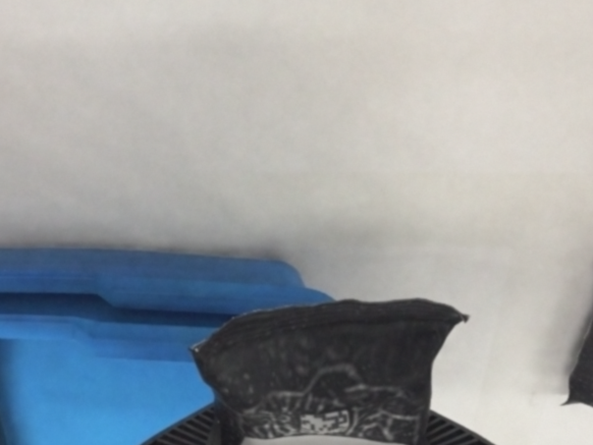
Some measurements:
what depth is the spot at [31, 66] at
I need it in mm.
Approx. 287 millimeters
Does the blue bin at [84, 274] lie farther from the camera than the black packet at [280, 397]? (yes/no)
Yes
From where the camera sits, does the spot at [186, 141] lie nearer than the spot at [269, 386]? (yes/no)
No
